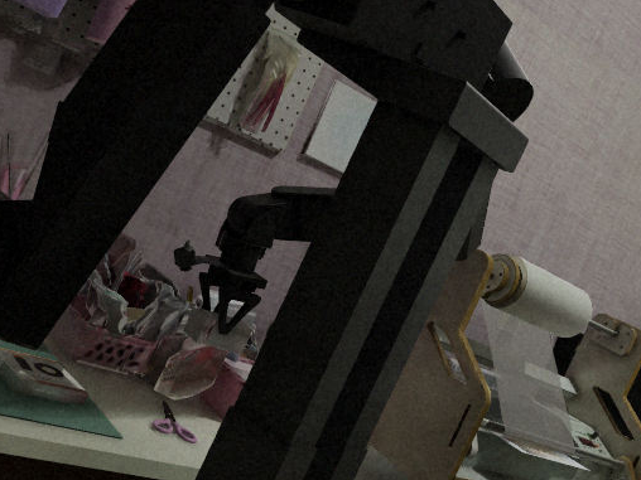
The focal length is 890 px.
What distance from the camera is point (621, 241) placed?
7.875ft

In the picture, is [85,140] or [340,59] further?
[340,59]

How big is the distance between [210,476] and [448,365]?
72.0 centimetres

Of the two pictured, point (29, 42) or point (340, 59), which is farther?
point (29, 42)

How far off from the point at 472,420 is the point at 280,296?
1.836 ft

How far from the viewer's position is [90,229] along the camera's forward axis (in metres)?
0.688

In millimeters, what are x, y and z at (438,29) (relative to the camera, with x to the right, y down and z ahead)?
(112, -201, 853)

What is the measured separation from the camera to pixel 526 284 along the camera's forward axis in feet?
5.043

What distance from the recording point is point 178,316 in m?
1.460

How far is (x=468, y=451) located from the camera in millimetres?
1377

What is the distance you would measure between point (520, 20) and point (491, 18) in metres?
1.096

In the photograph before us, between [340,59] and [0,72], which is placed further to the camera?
[0,72]

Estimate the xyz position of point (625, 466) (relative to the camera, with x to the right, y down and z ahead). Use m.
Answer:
(0.582, 0.434, 1.710)

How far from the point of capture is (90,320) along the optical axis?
4.738ft

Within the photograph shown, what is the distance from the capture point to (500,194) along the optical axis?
6.828 ft

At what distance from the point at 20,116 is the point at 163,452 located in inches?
23.35

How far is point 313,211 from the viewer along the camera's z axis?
4.475 ft
